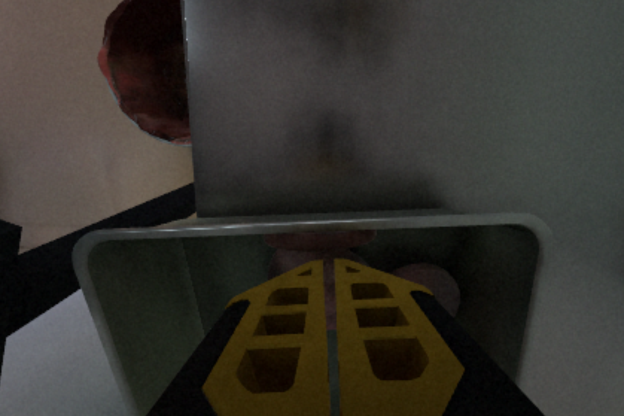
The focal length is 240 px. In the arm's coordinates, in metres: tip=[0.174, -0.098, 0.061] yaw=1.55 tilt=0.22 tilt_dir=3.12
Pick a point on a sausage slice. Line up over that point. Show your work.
Sausage slice: at (349, 237)
Where the gripper would land: (327, 239)
Error right in the picture ~ 0.009 m
Error up in the picture ~ 0.009 m
Picture right, in the arm's axes = (cos(yaw), sin(yaw)) = (cos(1.55), sin(1.55)) = (0.021, 1.000)
Picture up, in the arm's axes = (-sin(yaw), cos(yaw)) = (-1.000, 0.021)
Move = error right * picture right + error up * picture up = 0.009 * (0.021, 1.000) + 0.009 * (-1.000, 0.021) = (-0.009, 0.009) m
New position = tip + move = (0.174, -0.098) + (-0.009, 0.009) = (0.165, -0.089) m
Distance to move = sqrt((-0.009)**2 + 0.009**2) = 0.013 m
Lined up before moving (within 0.02 m)? 0.013 < 0.02, so yes
